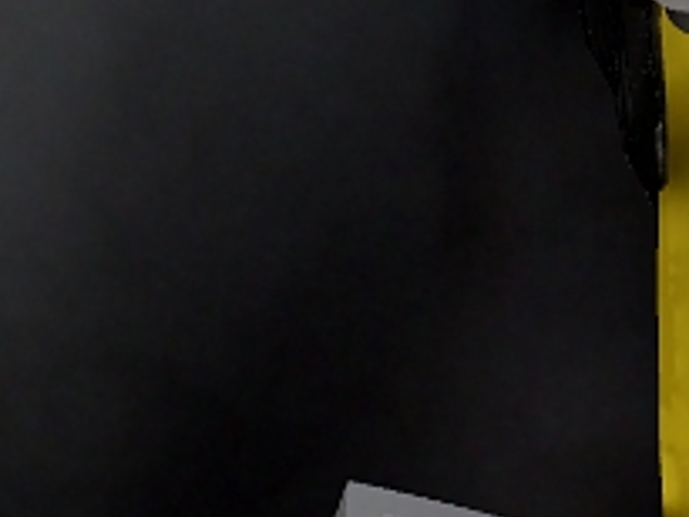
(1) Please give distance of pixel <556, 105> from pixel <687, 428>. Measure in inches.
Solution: They're about 4.9 inches apart.
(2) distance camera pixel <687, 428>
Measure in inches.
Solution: It's about 14.4 inches away.
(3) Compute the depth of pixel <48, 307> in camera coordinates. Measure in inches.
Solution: Pixel <48, 307> sits about 18.9 inches away.
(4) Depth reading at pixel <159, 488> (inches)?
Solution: It's about 18.0 inches away.
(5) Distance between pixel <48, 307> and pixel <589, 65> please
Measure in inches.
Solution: Looks like 5.8 inches.
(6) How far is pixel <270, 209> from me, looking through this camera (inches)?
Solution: Depth: 18.7 inches.
